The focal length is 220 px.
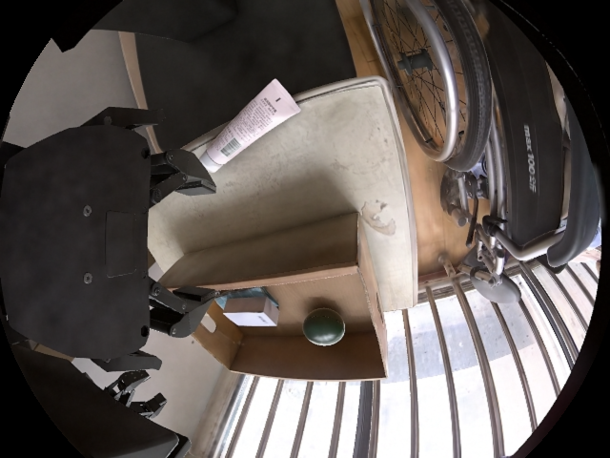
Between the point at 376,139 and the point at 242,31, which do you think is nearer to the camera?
the point at 376,139

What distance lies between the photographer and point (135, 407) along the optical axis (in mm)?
223

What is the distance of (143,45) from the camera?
348 millimetres

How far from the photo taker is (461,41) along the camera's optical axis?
137mm

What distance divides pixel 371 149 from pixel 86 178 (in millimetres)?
252

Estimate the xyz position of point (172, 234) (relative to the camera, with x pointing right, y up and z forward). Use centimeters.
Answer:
(-26.1, -1.0, 37.5)

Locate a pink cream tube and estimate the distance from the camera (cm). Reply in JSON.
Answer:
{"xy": [239, 137], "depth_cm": 23.4}

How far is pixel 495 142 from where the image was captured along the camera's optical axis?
247 mm

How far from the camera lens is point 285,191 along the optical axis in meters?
0.284

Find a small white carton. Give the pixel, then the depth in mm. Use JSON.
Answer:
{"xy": [255, 306], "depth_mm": 358}

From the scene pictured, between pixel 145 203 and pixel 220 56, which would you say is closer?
pixel 145 203

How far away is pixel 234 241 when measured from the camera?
34.7 cm

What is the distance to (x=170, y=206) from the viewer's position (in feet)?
1.120

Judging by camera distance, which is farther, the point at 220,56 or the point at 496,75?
the point at 220,56

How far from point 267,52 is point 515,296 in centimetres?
86.3

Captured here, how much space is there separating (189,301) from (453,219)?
0.660 m

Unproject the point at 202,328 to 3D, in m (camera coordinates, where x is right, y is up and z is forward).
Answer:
(-0.211, -0.206, 0.386)

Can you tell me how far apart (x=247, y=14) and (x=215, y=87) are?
19.2cm

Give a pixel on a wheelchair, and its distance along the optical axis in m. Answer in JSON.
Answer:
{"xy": [526, 126], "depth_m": 0.145}

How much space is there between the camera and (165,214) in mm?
353

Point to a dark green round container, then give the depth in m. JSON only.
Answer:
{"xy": [330, 313], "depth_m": 0.351}
